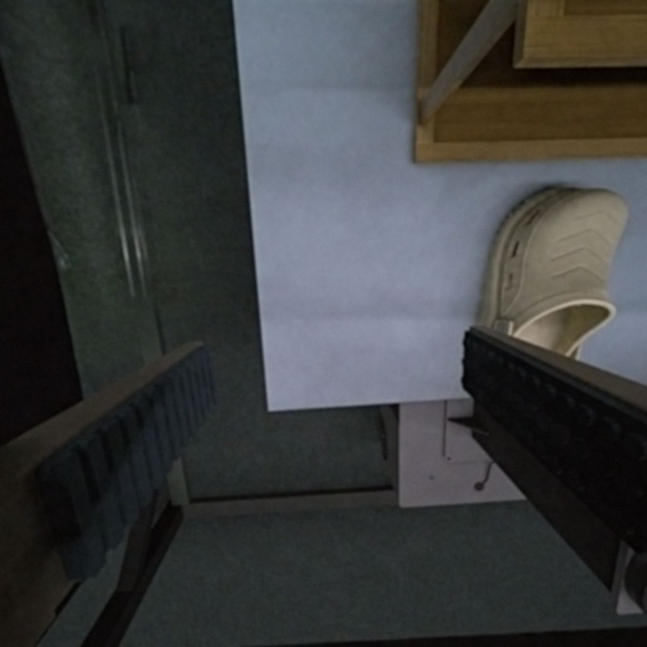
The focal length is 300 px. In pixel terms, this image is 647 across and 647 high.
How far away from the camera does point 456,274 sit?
1.248ft

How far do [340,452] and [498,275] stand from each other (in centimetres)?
96.1

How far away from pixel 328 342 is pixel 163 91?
0.981m

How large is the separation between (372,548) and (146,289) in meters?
1.314

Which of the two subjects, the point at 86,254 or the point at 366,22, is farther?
the point at 86,254

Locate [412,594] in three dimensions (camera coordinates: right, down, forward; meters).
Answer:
(0.381, 1.165, 1.286)

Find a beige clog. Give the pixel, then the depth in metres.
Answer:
(531, 246), 0.325 metres

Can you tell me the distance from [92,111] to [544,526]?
2191mm

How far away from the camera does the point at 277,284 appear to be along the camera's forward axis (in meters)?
0.377

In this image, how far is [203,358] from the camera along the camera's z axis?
8.4cm

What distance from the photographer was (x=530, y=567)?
50.12 inches

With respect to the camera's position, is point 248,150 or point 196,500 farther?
point 196,500

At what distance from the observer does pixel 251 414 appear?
109.6 centimetres

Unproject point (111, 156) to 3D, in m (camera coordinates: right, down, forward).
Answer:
(-0.625, -0.492, 0.883)

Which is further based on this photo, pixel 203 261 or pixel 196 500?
pixel 196 500

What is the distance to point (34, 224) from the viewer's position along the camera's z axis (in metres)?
0.897

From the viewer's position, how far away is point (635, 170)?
1.185 ft

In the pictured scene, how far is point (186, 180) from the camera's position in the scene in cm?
93.0
